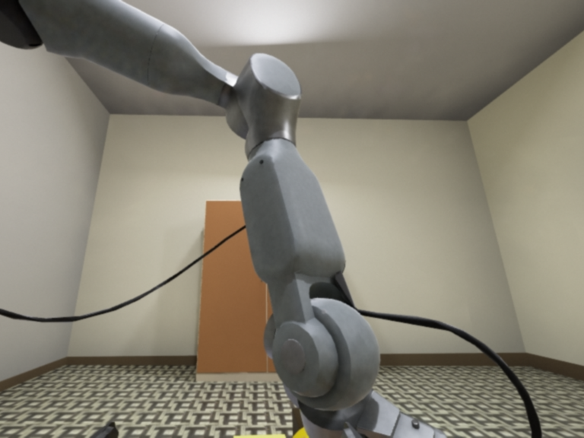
Can you measure the point at x=18, y=14 to the point at x=188, y=46? I need it in cm. 19.6
Can you measure the point at x=425, y=429 to the point at x=272, y=277? I need it in cm. 17.4
Can you measure the point at x=260, y=261 to the point at x=297, y=171? I need it in cm. 11.8
How far away from the viewer does the point at x=351, y=334 sit? I need it in cm. 22.0
Find the depth of the point at x=18, y=14. I need it in cm. 26.1
what depth is the point at x=425, y=429 at
I need it in cm. 22.7
Compute the depth of the point at x=272, y=277 in camera coordinates. I need it in cm. 25.1
